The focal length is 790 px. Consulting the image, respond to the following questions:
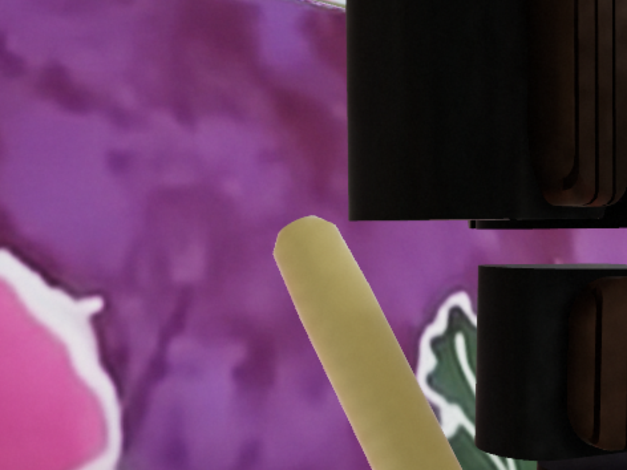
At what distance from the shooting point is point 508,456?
0.08m

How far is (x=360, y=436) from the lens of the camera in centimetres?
9.7

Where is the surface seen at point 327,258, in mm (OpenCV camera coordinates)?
(2, 3, 101)

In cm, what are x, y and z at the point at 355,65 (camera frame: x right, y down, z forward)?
(0.3, -1.0, 4.7)

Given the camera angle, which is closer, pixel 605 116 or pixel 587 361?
pixel 605 116

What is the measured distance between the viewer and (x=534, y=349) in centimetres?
7.8

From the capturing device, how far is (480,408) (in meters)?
0.08

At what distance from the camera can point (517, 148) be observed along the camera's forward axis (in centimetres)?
4.5

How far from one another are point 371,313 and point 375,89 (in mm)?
57

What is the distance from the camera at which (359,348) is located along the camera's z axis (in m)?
0.10

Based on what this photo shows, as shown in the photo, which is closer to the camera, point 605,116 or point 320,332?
point 605,116

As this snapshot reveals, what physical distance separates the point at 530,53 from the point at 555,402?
0.04 metres

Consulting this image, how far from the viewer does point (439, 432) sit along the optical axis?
0.314 feet

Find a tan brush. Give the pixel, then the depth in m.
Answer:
(347, 312), 0.099 m

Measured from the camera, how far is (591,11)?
4.9cm

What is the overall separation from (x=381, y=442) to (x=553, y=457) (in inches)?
0.91

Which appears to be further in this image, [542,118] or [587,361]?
[587,361]
